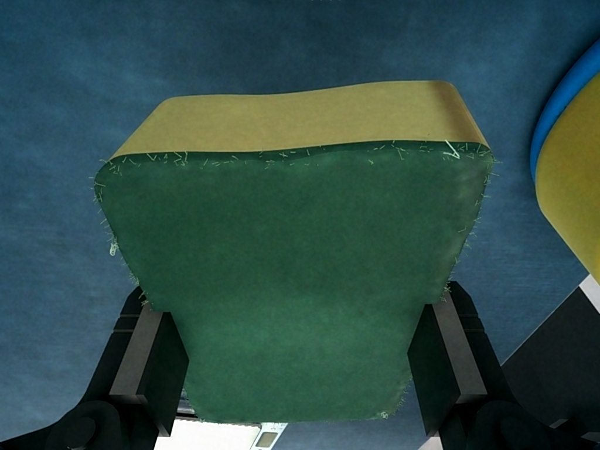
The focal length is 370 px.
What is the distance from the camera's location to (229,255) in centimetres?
7.2

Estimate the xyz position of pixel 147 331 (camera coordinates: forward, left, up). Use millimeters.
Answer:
(80, 33, -23)

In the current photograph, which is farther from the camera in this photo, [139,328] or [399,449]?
[399,449]

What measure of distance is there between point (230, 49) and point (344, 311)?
0.103 meters

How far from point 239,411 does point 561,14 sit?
17.4 cm

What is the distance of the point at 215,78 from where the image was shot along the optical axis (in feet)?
0.463

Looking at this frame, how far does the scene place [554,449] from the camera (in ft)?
0.220

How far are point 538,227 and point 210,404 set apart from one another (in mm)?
181

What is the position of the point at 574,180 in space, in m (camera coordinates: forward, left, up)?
(0.130, -0.096, 0.016)

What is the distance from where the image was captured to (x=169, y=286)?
78 mm

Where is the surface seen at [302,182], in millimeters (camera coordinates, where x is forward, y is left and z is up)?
(61, 0, 7)

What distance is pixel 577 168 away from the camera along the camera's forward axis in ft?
0.422

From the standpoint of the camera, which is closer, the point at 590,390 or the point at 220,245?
the point at 220,245

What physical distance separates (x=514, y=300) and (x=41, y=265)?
11.19 inches

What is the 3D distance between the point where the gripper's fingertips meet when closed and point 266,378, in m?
0.028

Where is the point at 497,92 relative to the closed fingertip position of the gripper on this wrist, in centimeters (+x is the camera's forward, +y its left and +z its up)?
(4.3, -7.8, 7.0)

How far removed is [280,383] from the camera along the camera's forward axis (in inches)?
4.28

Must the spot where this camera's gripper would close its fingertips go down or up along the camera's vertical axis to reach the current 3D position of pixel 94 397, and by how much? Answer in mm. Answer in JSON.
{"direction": "down", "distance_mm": 17}

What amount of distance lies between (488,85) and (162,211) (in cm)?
13.7

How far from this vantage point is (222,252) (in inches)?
2.81

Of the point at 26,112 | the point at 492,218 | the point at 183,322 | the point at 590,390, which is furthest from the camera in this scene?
the point at 590,390

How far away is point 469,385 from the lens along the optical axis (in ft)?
0.235

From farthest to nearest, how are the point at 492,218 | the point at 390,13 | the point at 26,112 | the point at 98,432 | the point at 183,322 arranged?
the point at 492,218
the point at 26,112
the point at 390,13
the point at 183,322
the point at 98,432

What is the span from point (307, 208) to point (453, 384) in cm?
4.5

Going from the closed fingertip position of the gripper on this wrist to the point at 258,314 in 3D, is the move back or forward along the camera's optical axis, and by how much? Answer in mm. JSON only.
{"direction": "back", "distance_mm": 18}

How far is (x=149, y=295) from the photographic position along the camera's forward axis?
0.080 meters
